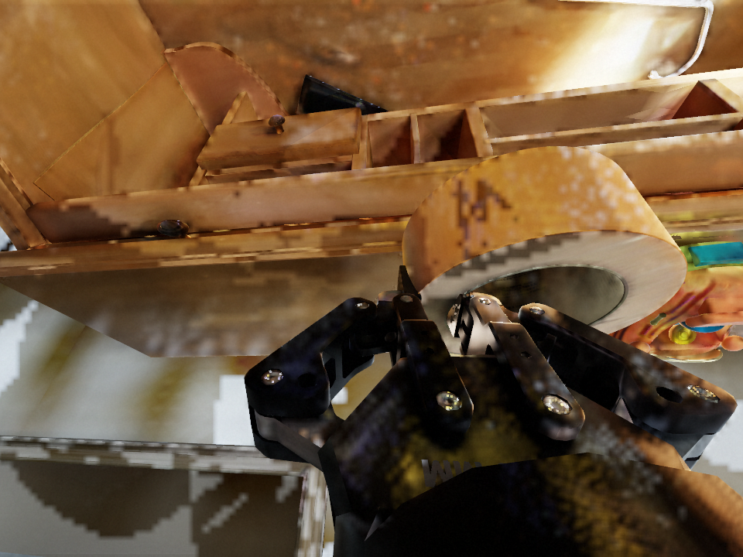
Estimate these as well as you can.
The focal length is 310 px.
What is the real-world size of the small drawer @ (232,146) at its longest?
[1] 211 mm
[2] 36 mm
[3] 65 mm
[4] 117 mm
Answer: [1]
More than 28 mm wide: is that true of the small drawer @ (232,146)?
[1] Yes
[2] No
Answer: [1]
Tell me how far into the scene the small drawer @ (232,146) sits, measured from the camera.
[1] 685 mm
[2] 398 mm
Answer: [2]
